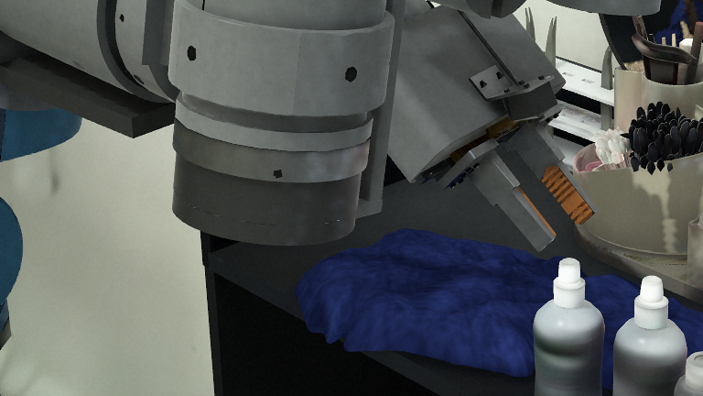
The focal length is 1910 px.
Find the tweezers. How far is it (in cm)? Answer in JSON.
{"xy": [605, 73], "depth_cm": 154.8}
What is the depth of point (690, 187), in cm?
137.6
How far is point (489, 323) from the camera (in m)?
1.296
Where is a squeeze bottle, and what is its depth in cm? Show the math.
Location: (571, 350)
Opposite edges: (533, 347), (603, 347)
Apparent size = 603 - 533 = 70 px
Real size: about 4.4 cm
Distance = focal length * real size / apparent size = 1910 * 4.4 / 70 = 120.1 cm
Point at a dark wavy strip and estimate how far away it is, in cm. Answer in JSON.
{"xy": [662, 54], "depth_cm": 139.6}
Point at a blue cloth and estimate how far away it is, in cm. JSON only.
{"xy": [483, 313], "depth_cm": 130.4}
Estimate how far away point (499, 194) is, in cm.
118.6
